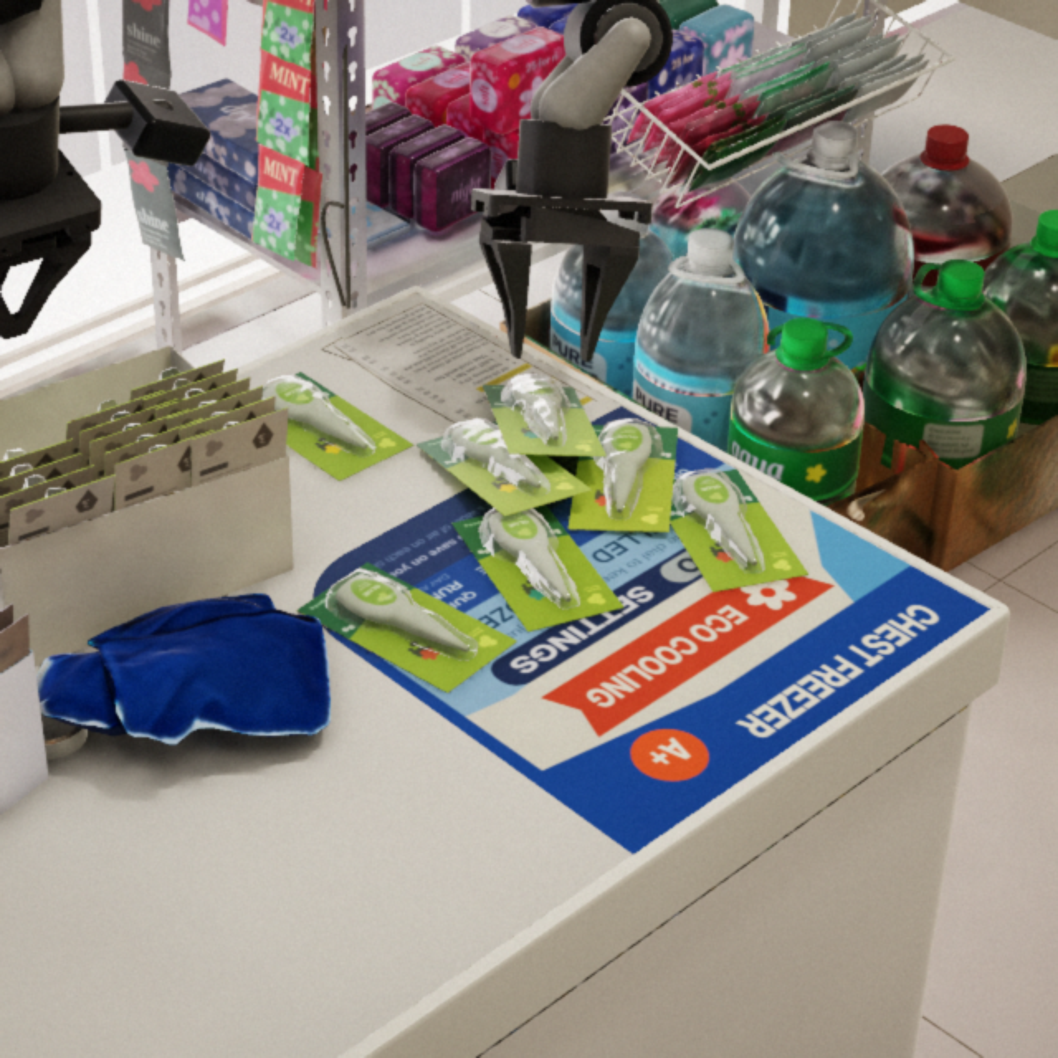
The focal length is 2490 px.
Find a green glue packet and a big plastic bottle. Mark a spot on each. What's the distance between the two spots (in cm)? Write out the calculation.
Green glue packet: pixel (321, 430), depth ~ 156.2 cm
Big plastic bottle: pixel (949, 390), depth ~ 277.2 cm
Gap across the image ~ 60.6 cm
Depth gap = 277.2 - 156.2 = 121.0 cm
Total distance = sqrt(gap across the image**2 + depth gap**2) = sqrt(60.6**2 + 121.0**2) = 135.3 cm
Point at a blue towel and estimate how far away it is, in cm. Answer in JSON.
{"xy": [237, 653], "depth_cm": 132.7}
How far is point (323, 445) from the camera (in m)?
1.560
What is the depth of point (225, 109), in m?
2.925
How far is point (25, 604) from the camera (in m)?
1.353
